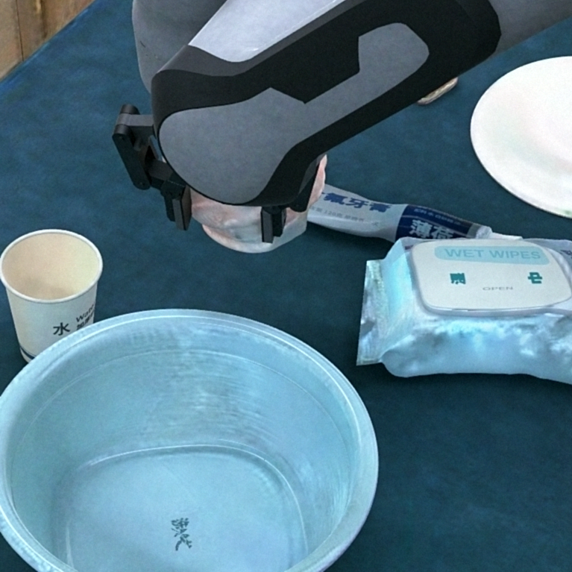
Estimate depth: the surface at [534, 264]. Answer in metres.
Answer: 1.59 m, roughly.
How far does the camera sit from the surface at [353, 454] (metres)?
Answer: I'd say 1.44 m.
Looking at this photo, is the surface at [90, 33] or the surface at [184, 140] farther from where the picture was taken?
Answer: That's the surface at [90, 33].
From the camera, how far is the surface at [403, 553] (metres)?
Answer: The depth is 1.49 m.
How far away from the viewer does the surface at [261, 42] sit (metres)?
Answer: Maybe 1.14 m.
